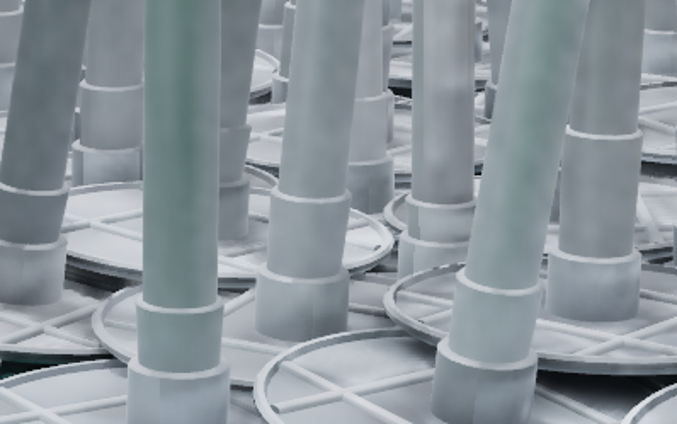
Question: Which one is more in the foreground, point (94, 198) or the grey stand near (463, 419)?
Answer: The grey stand near (463, 419)

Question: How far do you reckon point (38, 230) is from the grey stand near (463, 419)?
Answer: 13.2 cm

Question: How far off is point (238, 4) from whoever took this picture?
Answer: 71.7 cm

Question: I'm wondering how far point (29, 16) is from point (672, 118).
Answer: 28.6 cm

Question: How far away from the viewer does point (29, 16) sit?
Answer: 67.4 cm

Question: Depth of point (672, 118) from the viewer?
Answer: 89.8 cm

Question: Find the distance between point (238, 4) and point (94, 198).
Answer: 7.8 cm

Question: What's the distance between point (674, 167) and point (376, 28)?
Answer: 13.2 cm

